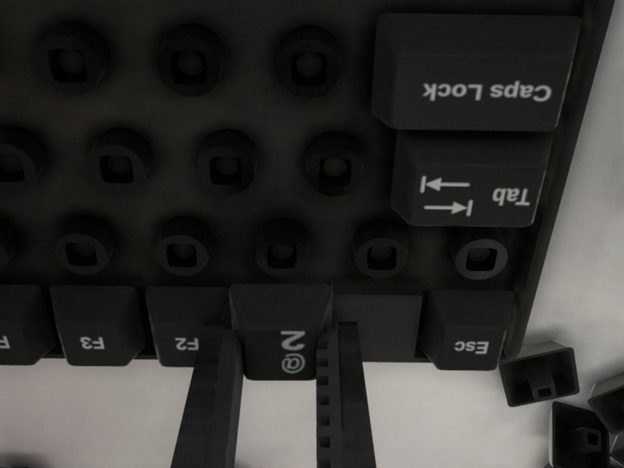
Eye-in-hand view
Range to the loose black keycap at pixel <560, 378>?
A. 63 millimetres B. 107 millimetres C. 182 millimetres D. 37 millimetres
C. 182 millimetres
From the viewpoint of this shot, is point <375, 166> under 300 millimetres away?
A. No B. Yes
B. Yes
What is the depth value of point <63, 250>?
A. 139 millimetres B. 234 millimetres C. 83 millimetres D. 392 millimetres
A. 139 millimetres
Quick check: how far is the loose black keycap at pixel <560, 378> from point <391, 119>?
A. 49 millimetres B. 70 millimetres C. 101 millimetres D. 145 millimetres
C. 101 millimetres
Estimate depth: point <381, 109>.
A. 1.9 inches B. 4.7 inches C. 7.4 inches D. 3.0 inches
B. 4.7 inches
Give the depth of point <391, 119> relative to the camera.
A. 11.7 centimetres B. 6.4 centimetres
A. 11.7 centimetres
